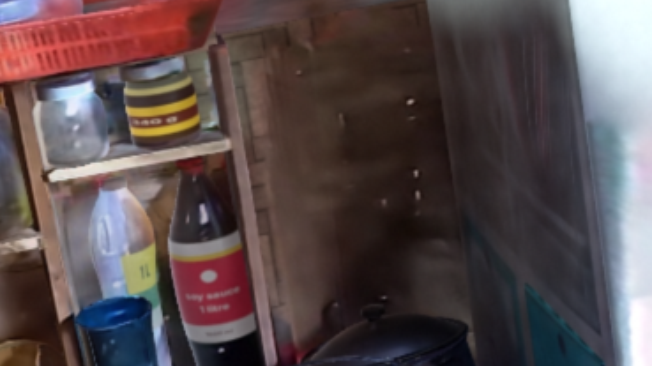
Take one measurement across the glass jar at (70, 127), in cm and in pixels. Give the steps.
Actual size ~ 7.1 cm
Endpoints: (65, 99), (79, 167)
Size in pixels = sqrt((79 - 65)**2 + (167 - 99)**2) = 69 px
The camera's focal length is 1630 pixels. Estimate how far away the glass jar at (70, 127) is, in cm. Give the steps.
Distance from the camera = focal length * actual size / size in pixels = 1630 * 7.1 / 69 = 167.7 cm
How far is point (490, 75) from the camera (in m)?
1.51
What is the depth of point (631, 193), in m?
1.28
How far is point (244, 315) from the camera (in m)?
1.75
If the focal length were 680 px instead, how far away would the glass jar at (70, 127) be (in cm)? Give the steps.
Distance from the camera = focal length * actual size / size in pixels = 680 * 7.1 / 69 = 70.0 cm
